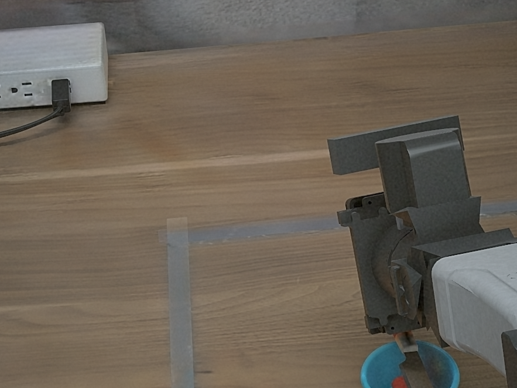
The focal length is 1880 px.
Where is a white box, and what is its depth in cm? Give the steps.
Position in the image: (28, 64)
Edge pixels: (27, 27), (33, 108)
Size in pixels = √((33 − 27)² + (108 − 27)²) = 81 px
Physical size ≈ 8.1 cm
Depth = focal length × physical size ÷ size in pixels = 1880 × 8.1 ÷ 81 = 188.0 cm
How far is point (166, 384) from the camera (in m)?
1.497
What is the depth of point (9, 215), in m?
1.661
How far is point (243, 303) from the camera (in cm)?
156.0
